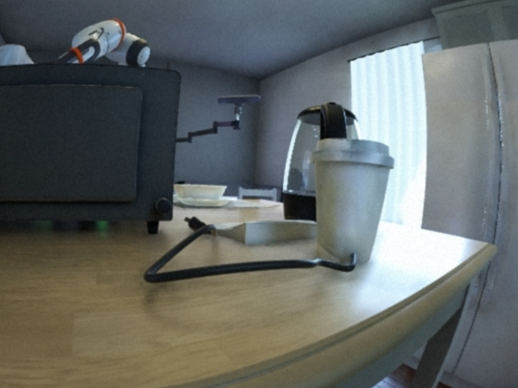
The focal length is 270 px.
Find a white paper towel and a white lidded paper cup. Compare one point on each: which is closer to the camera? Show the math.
White paper towel: at (252, 235), depth ≈ 31.8 cm
White lidded paper cup: at (360, 208), depth ≈ 23.7 cm
Depths: 23.7 < 31.8
Answer: white lidded paper cup
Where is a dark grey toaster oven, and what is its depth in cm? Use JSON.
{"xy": [46, 113], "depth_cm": 23.2}
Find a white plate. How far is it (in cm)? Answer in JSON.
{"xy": [202, 202], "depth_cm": 63.2}
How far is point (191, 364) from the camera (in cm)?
10.0
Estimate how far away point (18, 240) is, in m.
0.237
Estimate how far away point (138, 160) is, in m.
0.296
